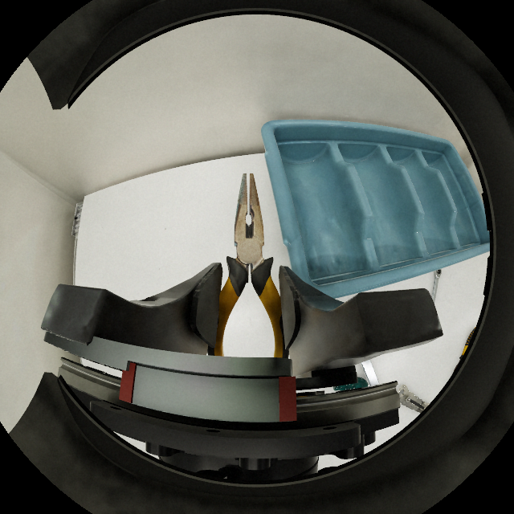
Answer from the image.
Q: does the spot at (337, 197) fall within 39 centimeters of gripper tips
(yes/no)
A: yes
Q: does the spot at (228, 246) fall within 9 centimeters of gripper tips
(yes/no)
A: no
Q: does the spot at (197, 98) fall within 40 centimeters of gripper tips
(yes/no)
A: yes
